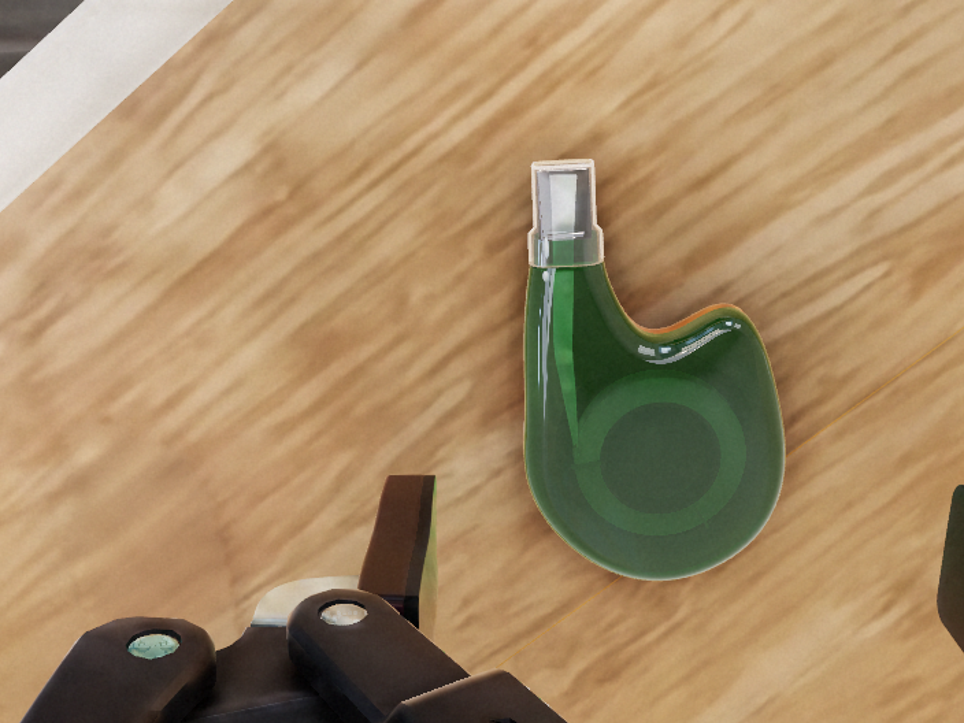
- How big is the sideways gap from the hand to the surface at (941,659), and which way? (in cm) Return JSON. Count right as positive.
- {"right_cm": 7.1}
- What's the spacing between the jaw tips and the green tape dispenser? (in cm) Return JSON.
- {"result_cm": 4.3}
- Tell me whether the surface at (673,51) or the surface at (91,262) is closer to the end effector's fingertips. Return JSON.
- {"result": "surface at (673,51)"}
- What's the forward offset of the surface at (941,659) from the fingertips along the tool axis? (in cm) Return JSON.
- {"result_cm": 5.9}
- Does pointing the jaws straight at the surface at (941,659) require an upward or a downward shift in the gripper camera image? Return JSON.
- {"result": "down"}
